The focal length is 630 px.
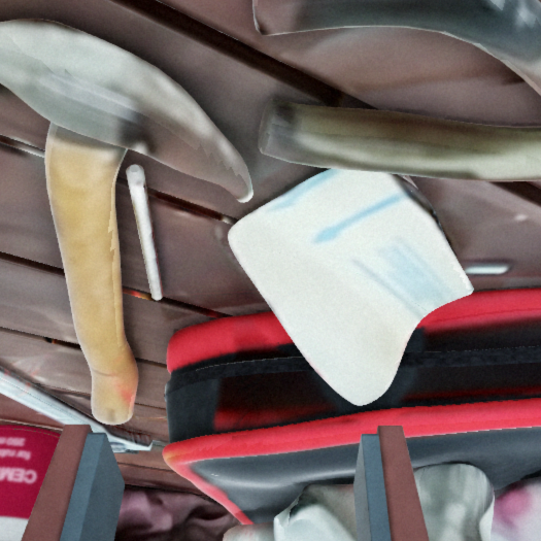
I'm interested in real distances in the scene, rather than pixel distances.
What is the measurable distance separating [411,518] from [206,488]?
0.846 ft

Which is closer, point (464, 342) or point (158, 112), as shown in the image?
point (158, 112)

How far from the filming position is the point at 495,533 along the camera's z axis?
31.0 cm

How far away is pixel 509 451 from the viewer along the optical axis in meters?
0.271

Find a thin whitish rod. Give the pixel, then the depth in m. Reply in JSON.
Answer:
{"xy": [138, 176], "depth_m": 0.209}

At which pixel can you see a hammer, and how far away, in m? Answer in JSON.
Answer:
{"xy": [120, 92], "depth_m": 0.159}

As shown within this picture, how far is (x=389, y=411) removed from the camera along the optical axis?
25.4 centimetres

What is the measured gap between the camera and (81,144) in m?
0.182

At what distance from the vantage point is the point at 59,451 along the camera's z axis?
10.7 cm

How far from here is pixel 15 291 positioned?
0.944 feet

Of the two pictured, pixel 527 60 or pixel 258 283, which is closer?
pixel 527 60

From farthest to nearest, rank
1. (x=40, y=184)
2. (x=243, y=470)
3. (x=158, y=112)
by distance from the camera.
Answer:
(x=243, y=470) → (x=40, y=184) → (x=158, y=112)

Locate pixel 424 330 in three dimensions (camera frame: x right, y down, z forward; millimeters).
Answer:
(67, 26, 273)

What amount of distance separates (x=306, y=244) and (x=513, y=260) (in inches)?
3.48

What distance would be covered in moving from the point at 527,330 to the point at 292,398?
10.3 centimetres

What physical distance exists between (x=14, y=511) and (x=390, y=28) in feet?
1.295

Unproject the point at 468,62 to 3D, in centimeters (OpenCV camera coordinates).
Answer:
(5.5, -5.7, 17.3)

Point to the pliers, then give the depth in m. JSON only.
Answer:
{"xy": [316, 134], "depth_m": 0.176}

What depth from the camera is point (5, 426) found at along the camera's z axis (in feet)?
1.466

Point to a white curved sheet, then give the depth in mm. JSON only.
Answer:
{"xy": [330, 274], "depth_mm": 246}

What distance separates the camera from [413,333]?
273 mm
